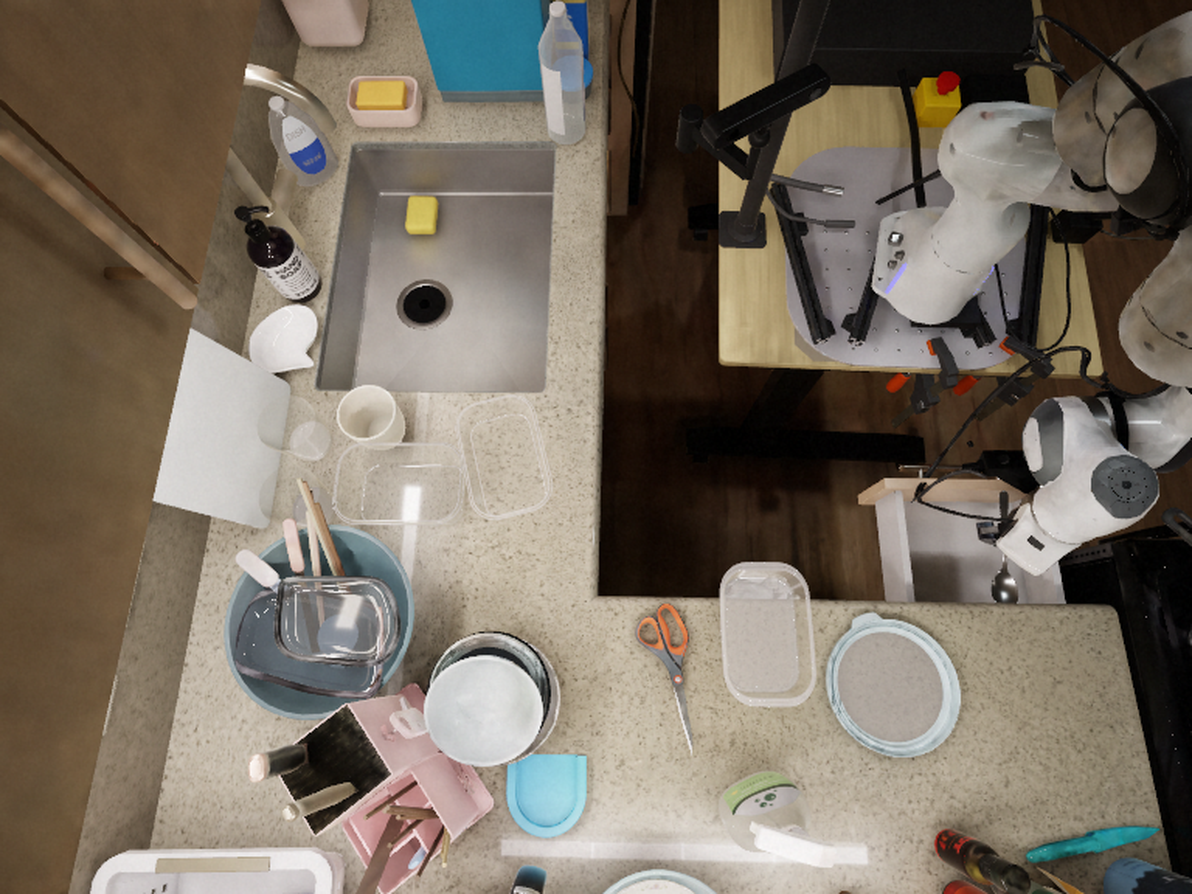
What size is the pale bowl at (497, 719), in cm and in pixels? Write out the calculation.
Physical size ≈ 15.1 cm
Opposite edges: (431, 737), (535, 685)
Size in the image = √((535 − 431)² + (737 − 685)²) = 116 px
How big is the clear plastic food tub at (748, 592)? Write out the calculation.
Physical size ≈ 19.8 cm
Opposite edges: (763, 562), (771, 705)
Size in the image = √((771 − 763)² + (705 − 562)²) = 143 px
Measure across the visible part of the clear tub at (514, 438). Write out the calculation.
Physical size ≈ 19.8 cm
Opposite edges: (490, 398), (516, 515)
Size in the image = √((516 − 490)² + (515 − 398)²) = 120 px
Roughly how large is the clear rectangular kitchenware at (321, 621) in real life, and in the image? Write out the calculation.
Physical size ≈ 16.6 cm
Opposite edges: (275, 621), (400, 621)
Size in the image = 400 − 275 = 125 px
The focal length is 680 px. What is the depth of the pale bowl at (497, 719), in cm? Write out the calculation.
Depth = focal length × physical size ÷ size in the image = 680 × 15.1 ÷ 116 = 88.5 cm
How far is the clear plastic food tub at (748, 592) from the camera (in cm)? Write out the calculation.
Depth = focal length × physical size ÷ size in the image = 680 × 19.8 ÷ 143 = 94.2 cm
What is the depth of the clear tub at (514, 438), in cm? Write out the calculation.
Depth = focal length × physical size ÷ size in the image = 680 × 19.8 ÷ 120 = 112.2 cm
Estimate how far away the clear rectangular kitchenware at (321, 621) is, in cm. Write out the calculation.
Depth = focal length × physical size ÷ size in the image = 680 × 16.6 ÷ 125 = 90.3 cm
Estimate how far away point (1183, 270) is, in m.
0.599
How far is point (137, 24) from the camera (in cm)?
46.9
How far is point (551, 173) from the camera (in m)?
1.385
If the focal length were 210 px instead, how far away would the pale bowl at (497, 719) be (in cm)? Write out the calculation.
Depth = focal length × physical size ÷ size in the image = 210 × 15.1 ÷ 116 = 27.3 cm
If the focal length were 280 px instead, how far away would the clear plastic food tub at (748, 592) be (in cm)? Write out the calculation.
Depth = focal length × physical size ÷ size in the image = 280 × 19.8 ÷ 143 = 38.8 cm
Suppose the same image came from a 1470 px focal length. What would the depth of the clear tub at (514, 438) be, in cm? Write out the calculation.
Depth = focal length × physical size ÷ size in the image = 1470 × 19.8 ÷ 120 = 242.6 cm
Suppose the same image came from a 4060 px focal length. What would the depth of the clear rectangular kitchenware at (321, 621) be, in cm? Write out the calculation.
Depth = focal length × physical size ÷ size in the image = 4060 × 16.6 ÷ 125 = 539.2 cm
